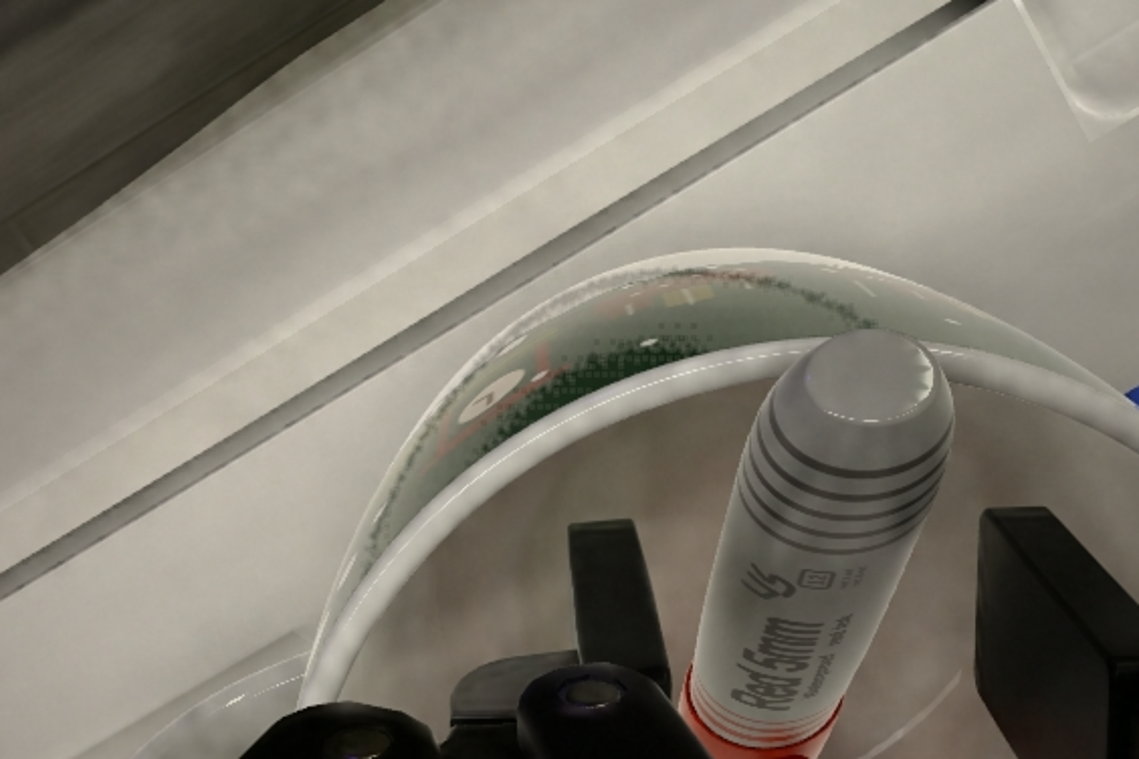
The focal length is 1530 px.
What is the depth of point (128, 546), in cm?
25.4
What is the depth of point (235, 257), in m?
0.258
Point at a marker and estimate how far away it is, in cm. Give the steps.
Position in the image: (814, 618)
Opposite edges: (729, 502), (902, 571)
Size in the image = sqrt((902 - 729)^2 + (571 - 502)^2) = 186 px
Real size ≈ 2.0 cm
Distance from the camera = focal length * real size / size in the image = 1530 * 2.0 / 186 = 16.5 cm
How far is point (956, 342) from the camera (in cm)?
15.6
